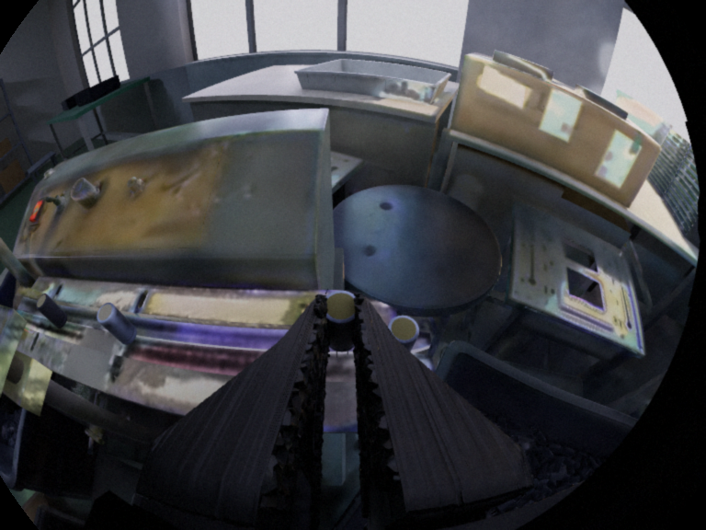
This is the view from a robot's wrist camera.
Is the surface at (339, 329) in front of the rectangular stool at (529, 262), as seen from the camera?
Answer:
Yes
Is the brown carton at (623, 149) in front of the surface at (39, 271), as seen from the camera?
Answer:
No
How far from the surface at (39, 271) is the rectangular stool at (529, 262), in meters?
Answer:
0.726 meters
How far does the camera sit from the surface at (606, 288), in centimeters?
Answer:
43.1 centimeters
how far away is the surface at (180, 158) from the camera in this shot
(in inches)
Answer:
6.6 inches
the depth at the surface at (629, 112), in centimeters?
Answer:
50.2 centimeters
